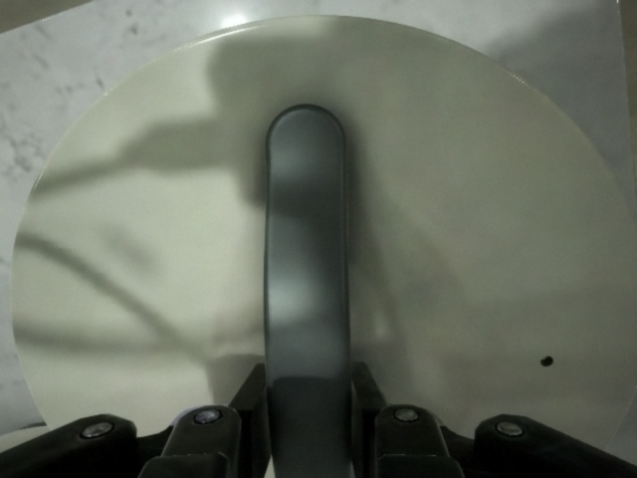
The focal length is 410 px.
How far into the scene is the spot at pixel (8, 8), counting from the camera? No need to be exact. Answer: 109 cm
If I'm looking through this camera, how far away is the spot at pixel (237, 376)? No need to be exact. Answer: 13 cm
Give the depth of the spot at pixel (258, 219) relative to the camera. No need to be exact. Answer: 12 cm
